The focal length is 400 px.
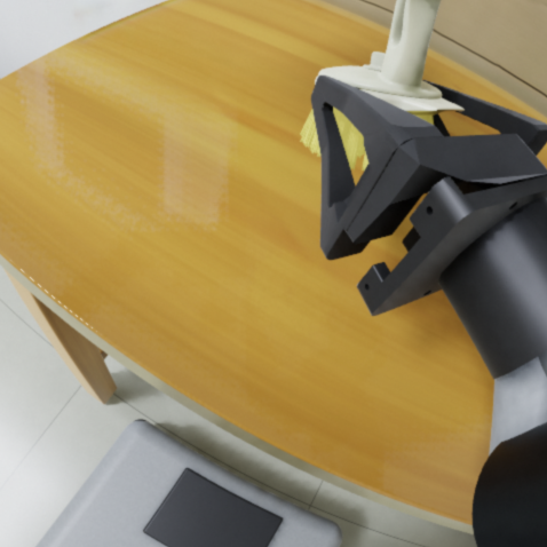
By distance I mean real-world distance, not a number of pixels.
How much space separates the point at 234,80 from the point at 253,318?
0.241 m

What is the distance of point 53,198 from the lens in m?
0.228

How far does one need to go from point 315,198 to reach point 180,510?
606 mm

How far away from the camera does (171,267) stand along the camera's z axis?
225 millimetres

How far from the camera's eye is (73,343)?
1.766 ft

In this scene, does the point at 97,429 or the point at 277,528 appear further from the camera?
the point at 97,429

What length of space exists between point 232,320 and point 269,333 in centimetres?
2.1

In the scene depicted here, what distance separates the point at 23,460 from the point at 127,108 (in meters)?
0.842

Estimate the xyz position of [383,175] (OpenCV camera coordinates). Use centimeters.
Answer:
(3.4, -2.9, 11.6)

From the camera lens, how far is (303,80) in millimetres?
370

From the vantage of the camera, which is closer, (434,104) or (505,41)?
(434,104)

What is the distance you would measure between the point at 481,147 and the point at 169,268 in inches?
6.84

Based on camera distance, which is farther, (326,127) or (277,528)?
(277,528)

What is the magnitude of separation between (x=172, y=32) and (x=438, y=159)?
0.390 m

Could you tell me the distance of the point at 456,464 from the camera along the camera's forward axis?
0.197 meters

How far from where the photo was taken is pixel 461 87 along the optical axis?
466 millimetres

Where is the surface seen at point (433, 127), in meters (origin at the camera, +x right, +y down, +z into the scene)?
(0.051, -0.044, 0.112)

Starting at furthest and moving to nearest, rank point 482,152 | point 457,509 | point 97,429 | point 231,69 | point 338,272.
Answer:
point 97,429, point 231,69, point 338,272, point 457,509, point 482,152

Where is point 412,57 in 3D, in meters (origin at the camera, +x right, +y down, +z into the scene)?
(0.059, -0.087, 0.141)

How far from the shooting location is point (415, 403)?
0.700ft

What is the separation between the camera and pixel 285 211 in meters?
0.268

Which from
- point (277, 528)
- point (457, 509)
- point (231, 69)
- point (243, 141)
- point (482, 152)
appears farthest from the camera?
point (277, 528)

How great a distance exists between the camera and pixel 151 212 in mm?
242
